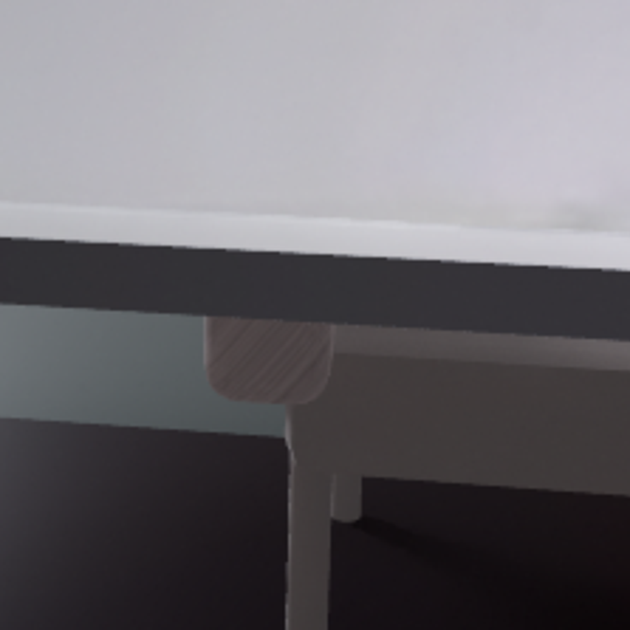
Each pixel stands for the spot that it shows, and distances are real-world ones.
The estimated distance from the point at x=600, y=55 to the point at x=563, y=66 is 13 mm.
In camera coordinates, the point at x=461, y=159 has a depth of 508 mm.
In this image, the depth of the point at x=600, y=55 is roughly 498 mm.
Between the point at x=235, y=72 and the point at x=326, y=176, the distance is 50 mm.
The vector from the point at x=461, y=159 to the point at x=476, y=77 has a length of 29 mm.
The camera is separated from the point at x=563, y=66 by 500 mm.
